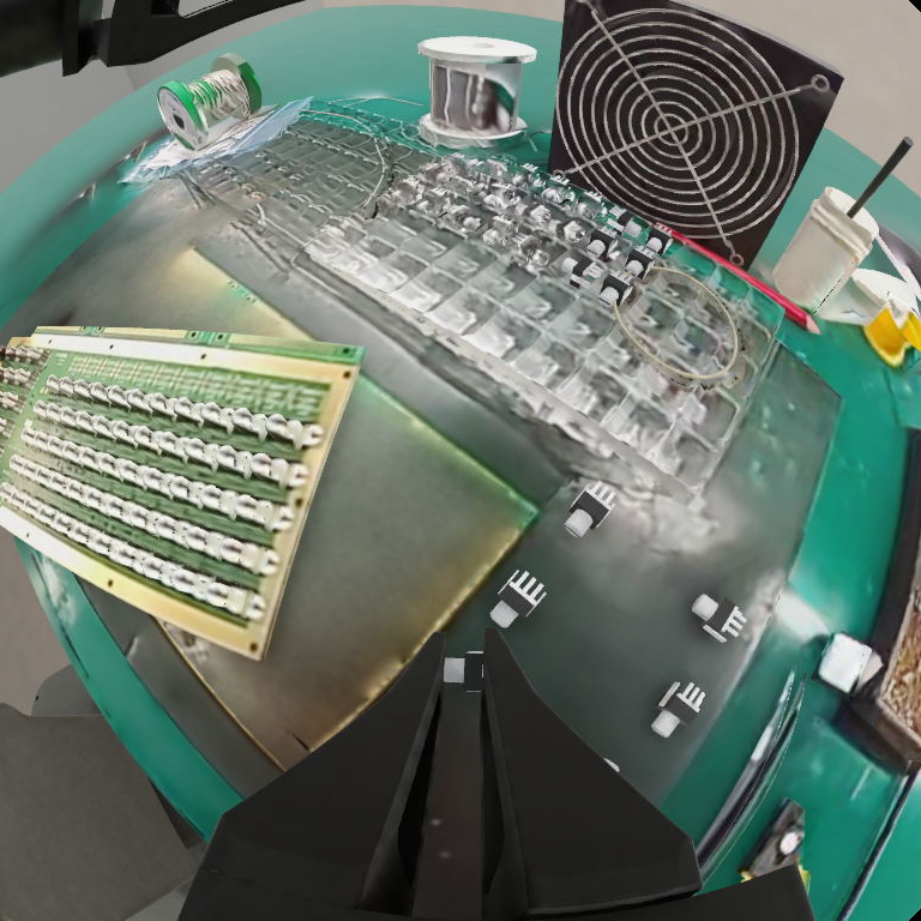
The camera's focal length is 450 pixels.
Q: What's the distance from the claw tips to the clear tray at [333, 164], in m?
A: About 0.260 m from the clear tray at [333, 164].
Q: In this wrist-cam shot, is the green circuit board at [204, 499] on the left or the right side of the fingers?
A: Should be left.
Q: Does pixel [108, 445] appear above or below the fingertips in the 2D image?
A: Pixel [108, 445] appears above the fingertips in the 2D image.
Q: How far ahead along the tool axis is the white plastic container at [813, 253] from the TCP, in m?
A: About 0.101 m, forward only.
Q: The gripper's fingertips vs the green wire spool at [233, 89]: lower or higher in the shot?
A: The gripper's fingertips are lower in the shot.
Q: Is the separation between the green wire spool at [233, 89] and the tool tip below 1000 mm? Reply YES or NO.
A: YES.
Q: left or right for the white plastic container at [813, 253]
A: Going by the photo, right.
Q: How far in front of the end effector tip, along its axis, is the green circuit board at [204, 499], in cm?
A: That'd be 2.3 cm.
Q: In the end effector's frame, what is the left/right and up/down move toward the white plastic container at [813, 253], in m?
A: Move the gripper 0.162 m right and 0.121 m up.
